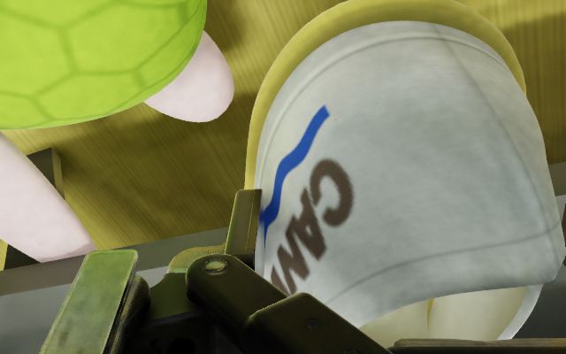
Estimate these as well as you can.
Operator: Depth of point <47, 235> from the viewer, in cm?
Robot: Somewhere near 24.4 cm.
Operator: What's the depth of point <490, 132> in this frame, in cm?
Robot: That's 11.2 cm.
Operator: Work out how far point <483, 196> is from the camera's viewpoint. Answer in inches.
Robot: I'd say 4.3 in.
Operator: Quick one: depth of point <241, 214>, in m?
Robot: Depth: 0.140 m.
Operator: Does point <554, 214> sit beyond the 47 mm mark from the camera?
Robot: yes
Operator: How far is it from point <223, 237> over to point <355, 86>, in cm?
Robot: roughly 11.5 cm
